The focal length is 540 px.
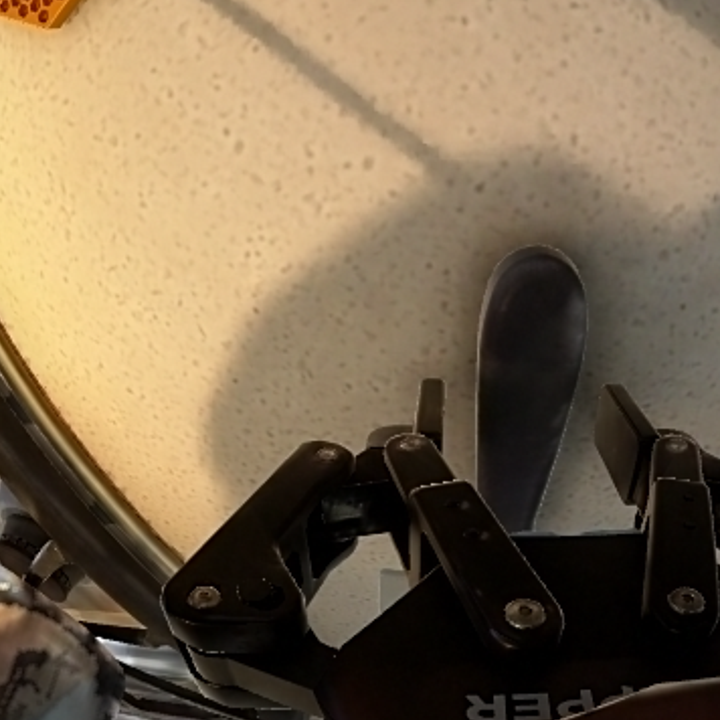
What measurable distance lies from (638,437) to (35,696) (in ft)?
0.941

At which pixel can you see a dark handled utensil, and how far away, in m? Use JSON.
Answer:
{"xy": [522, 393], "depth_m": 0.151}

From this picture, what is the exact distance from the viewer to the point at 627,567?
81mm

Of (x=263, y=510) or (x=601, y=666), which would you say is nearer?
(x=601, y=666)

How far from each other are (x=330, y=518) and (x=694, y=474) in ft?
0.267

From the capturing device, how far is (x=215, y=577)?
0.082 m

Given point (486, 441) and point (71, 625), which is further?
point (71, 625)

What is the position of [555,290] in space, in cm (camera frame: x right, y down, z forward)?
(5.0, -1.8, 13.1)

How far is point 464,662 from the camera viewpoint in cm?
6.8

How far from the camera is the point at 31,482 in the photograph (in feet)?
0.671

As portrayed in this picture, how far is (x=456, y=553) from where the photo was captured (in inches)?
3.23

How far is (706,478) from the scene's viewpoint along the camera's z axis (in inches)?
4.18

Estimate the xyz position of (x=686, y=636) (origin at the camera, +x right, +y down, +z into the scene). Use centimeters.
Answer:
(4.5, 4.2, 6.0)

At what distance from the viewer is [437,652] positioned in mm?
70

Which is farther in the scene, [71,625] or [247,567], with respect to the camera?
[71,625]

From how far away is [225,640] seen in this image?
0.075 m

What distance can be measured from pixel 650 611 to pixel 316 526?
0.250ft

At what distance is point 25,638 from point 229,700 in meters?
0.214
